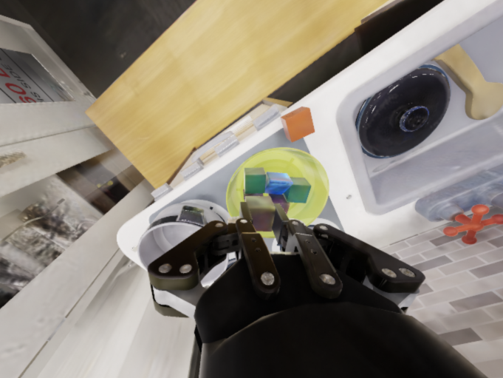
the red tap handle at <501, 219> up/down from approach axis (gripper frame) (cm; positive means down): +2
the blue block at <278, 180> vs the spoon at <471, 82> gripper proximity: blue block
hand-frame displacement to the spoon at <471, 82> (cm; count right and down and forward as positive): (+29, -13, +12)
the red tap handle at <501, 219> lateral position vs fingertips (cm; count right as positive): +28
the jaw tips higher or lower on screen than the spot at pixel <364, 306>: higher
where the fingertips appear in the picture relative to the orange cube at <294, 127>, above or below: below
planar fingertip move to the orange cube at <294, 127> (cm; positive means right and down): (+4, -7)
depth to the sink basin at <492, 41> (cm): 23
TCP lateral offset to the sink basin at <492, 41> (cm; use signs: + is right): +30
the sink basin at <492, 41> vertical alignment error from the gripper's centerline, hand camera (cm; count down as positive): -17
